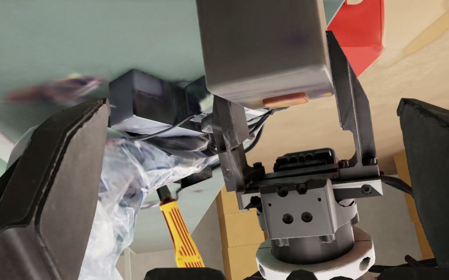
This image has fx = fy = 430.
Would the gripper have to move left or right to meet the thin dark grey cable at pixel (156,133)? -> Left, judging by the image.
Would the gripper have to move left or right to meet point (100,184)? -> Left, judging by the image.
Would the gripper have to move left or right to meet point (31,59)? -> Left, judging by the image.
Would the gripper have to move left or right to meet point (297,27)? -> Right, judging by the image.
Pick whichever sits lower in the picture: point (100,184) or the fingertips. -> In the picture, point (100,184) appears lower than the fingertips.
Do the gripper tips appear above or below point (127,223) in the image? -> The gripper tips appear above point (127,223) in the image.
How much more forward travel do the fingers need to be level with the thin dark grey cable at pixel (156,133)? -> Around 28.6 cm forward.
